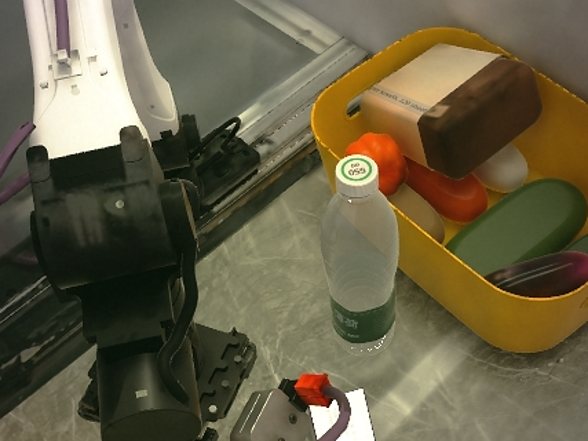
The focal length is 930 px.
Please compare pixel (249,199) and the clear bottle at (364,298) and say which is nearer to the camera. Answer: clear bottle at (364,298)
Can you estimate how far pixel (313,141) is from the clear bottle at (364,298)? Measure in cm. Just the number. Answer: 30
How far from the camera would you say pixel (313,141) is? Measure in cm. Just the number. Answer: 102
How far does pixel (237,146) lie from the point of view of this shot? Measure in cm. Just the number. Answer: 100
